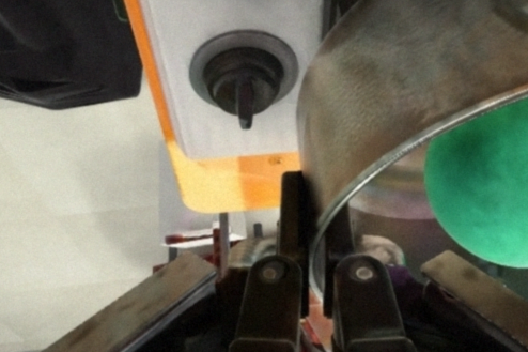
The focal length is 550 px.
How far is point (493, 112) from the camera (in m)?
0.158
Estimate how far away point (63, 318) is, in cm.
187.0
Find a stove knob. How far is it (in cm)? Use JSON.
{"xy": [251, 88], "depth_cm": 23.4}
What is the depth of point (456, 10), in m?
0.120
